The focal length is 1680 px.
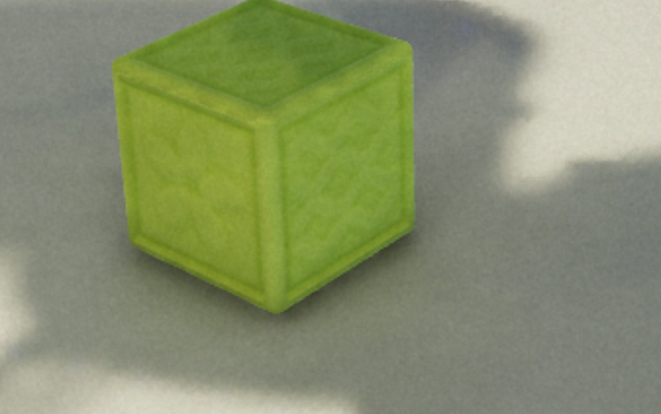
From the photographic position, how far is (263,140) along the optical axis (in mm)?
380

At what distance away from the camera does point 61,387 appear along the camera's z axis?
1.257 ft

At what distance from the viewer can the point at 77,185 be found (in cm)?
46.6

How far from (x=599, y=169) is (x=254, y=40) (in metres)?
0.11

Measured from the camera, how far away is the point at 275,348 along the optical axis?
394mm

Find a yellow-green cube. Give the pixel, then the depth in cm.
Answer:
(216, 110), 38.7 cm

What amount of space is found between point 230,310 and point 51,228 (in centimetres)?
6.5

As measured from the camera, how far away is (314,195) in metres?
0.40

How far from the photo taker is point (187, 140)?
0.40 metres

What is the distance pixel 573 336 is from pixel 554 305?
0.01 meters

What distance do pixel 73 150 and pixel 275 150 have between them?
0.393ft

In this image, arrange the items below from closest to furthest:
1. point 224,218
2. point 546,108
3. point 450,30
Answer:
point 224,218
point 546,108
point 450,30

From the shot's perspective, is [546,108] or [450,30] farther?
[450,30]

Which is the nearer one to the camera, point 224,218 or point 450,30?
point 224,218

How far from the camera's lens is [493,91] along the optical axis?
0.51 meters

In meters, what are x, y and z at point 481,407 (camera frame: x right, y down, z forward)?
(0.033, 0.044, 0.372)

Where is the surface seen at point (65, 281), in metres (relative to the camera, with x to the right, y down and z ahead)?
(-0.067, 0.019, 0.423)

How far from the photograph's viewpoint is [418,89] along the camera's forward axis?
0.51 metres
